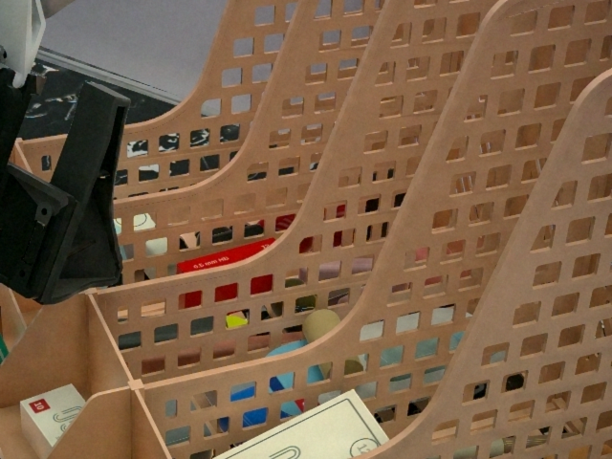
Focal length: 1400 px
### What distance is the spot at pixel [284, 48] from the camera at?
Approximately 79.6 cm.

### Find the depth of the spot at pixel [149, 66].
I'd estimate 112.3 cm.

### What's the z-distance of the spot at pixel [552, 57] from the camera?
Its depth is about 66.8 cm.

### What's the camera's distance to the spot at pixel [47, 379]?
Close to 75.5 cm.

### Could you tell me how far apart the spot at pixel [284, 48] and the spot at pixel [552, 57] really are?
It's about 18.3 cm.

